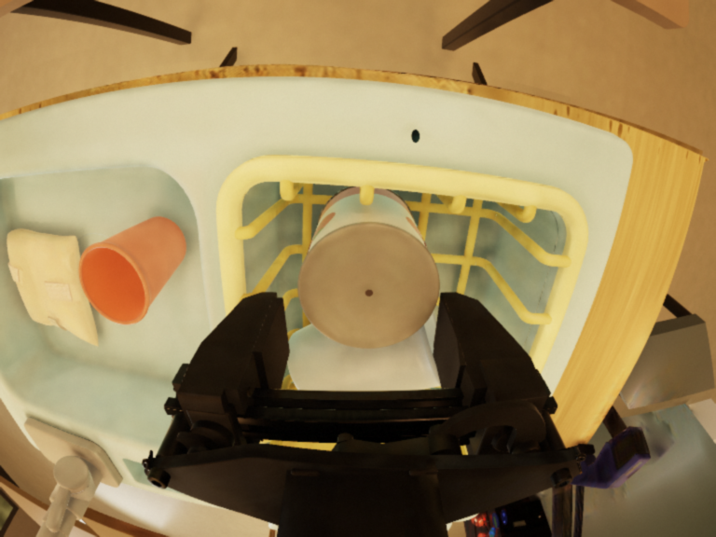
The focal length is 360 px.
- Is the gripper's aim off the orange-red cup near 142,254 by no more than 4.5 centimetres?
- Nope.
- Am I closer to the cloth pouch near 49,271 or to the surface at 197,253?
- The surface at 197,253.
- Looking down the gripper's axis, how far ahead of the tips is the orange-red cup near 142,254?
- Roughly 2.4 centimetres.
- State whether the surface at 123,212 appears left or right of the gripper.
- Left.
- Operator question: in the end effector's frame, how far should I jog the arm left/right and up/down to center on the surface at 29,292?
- Left: 23.2 centimetres, then down: 2.3 centimetres.
